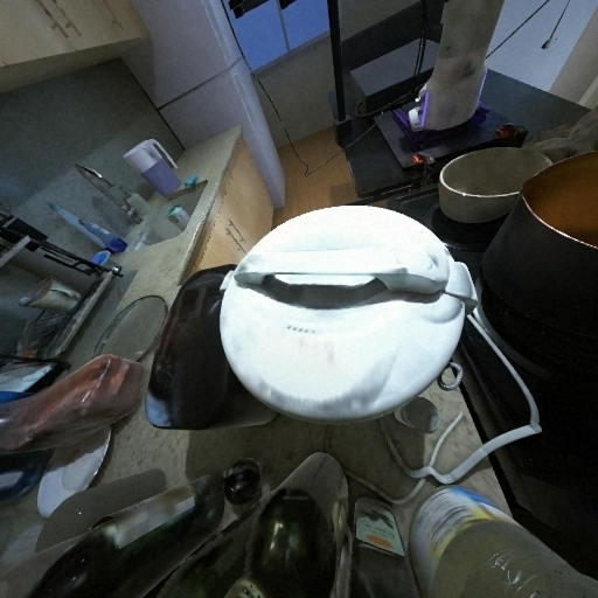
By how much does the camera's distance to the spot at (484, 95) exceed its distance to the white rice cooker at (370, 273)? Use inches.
20.2
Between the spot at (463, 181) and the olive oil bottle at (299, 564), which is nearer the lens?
olive oil bottle at (299, 564)
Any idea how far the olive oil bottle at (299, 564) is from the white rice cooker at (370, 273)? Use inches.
8.5
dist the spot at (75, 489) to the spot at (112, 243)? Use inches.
40.9
